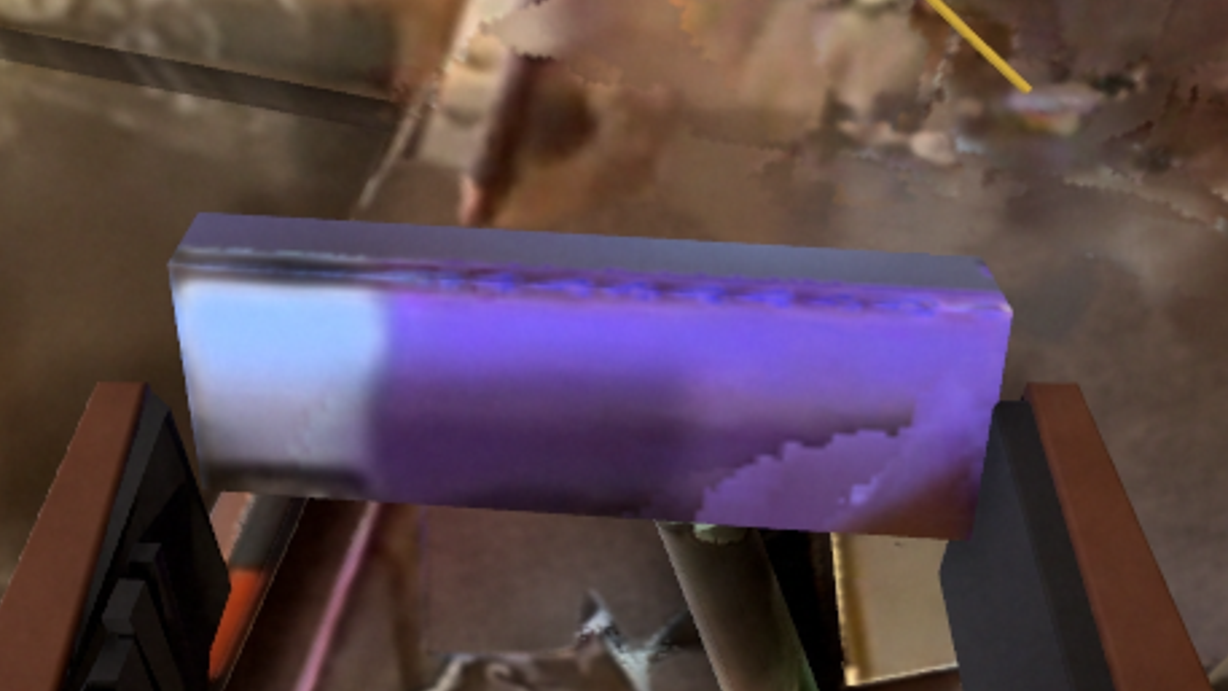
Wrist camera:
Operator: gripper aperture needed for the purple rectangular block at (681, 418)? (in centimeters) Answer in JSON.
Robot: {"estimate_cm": 2.4}
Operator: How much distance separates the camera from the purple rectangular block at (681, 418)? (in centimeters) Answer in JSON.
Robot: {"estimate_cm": 11.6}
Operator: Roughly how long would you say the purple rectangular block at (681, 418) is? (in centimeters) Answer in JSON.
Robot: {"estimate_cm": 6.7}
